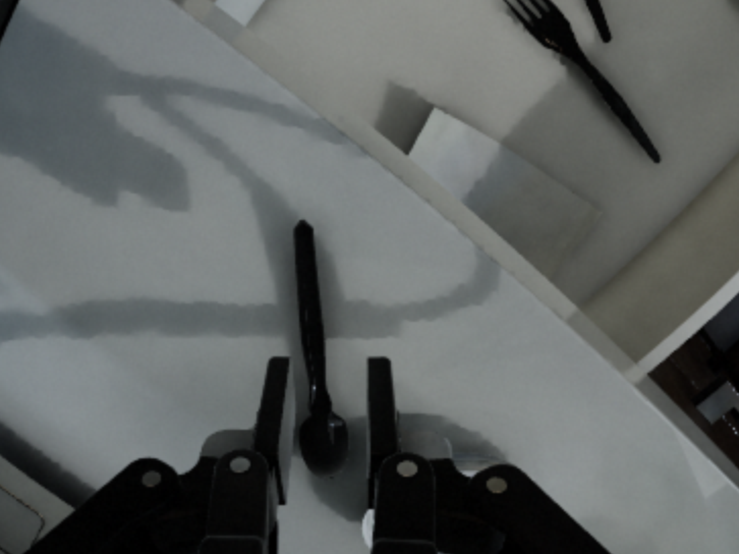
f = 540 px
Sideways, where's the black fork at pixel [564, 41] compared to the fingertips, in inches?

right 5.1in

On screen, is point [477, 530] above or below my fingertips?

below

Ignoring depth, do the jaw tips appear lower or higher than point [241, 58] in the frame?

lower

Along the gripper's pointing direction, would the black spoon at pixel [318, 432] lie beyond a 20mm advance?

yes

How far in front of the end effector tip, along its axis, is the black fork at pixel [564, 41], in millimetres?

approx. 188mm

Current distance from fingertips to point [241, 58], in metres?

approx. 0.107m

